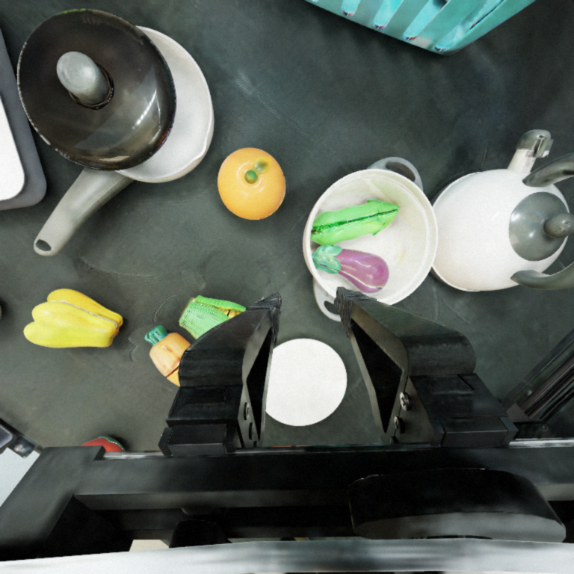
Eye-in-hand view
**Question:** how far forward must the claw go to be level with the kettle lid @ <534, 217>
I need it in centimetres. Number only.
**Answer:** 7.6

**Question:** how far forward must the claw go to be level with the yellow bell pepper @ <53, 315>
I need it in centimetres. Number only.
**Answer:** 3.1

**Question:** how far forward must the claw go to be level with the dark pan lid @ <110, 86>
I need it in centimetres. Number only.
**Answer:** 11.5

